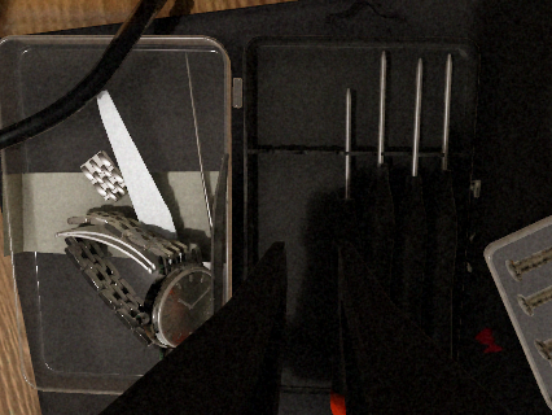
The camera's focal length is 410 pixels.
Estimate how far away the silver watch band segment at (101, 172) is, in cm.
14.3
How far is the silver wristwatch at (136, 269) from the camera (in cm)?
13.7
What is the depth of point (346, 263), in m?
0.094
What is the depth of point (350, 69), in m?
0.137
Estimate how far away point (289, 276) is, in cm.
14.8
